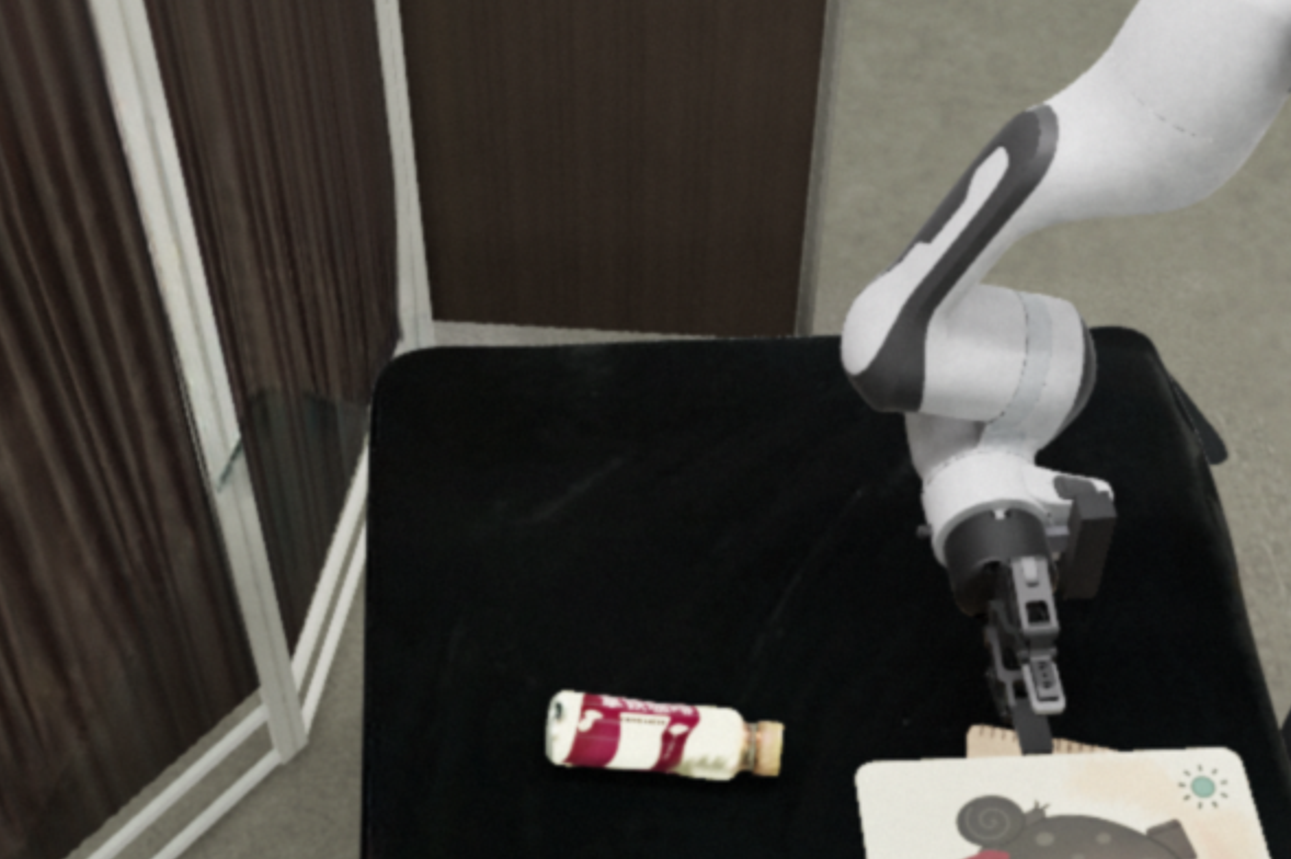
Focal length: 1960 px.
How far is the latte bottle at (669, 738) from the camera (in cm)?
145.8
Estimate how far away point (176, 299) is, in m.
1.764
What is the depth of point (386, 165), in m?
2.324
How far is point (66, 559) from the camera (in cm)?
183.9
